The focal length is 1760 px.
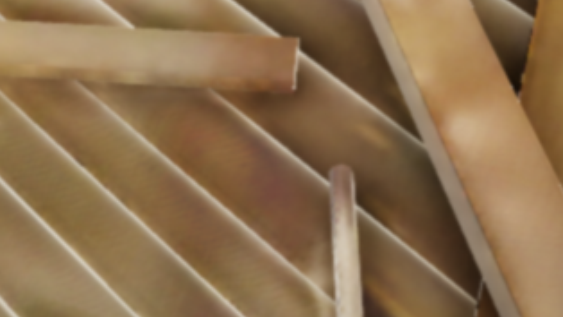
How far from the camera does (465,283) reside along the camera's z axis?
0.306 m

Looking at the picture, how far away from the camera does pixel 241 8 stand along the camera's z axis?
0.353 metres

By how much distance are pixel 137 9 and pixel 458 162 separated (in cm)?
8.5

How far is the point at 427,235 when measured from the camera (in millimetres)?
312

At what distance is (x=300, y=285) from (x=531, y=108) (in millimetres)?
55

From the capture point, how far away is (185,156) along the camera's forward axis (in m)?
0.326

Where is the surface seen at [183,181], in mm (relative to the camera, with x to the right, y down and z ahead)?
(-18, 4, 321)

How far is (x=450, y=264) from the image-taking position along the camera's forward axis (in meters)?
0.308

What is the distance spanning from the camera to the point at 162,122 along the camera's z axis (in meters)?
0.331

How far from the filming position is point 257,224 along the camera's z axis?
31.6cm

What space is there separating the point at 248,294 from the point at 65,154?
0.158ft

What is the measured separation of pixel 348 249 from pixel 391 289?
0.40 inches

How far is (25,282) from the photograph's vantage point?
306 millimetres

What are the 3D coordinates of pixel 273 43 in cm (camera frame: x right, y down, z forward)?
(-0.2, -2.2, 33.4)
